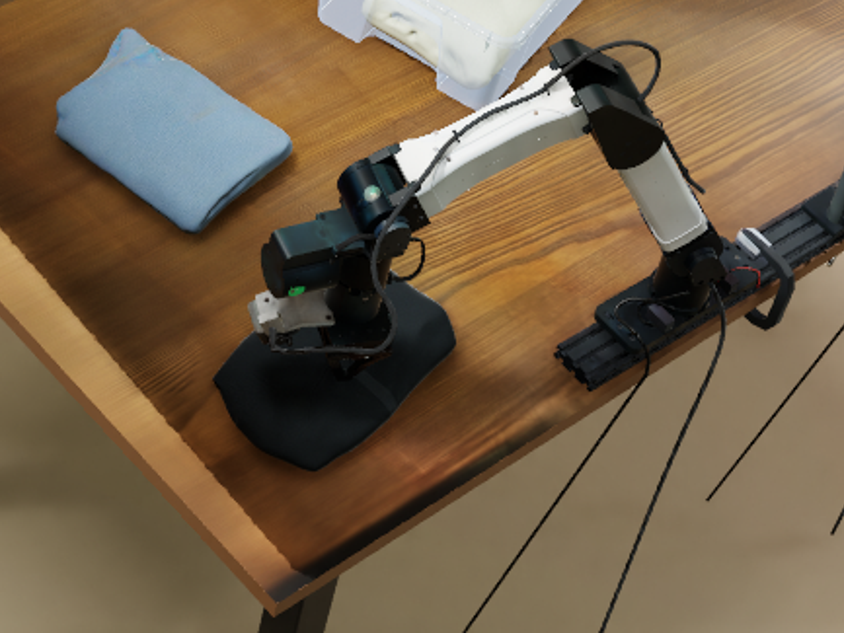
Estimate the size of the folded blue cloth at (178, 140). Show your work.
True span ≈ 22.3 cm
Opposite edges: (91, 75), (245, 190)
Span in pixels = √((245 − 91)² + (190 − 75)²) = 192 px
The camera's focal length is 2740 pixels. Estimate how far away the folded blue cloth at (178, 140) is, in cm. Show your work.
Depth = focal length × true span ÷ span in pixels = 2740 × 22.3 ÷ 192 = 318.2 cm
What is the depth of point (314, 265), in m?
2.629
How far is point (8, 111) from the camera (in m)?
3.035
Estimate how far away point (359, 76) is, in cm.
316.5
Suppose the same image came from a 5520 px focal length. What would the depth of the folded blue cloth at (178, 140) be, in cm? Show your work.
Depth = focal length × true span ÷ span in pixels = 5520 × 22.3 ÷ 192 = 641.1 cm
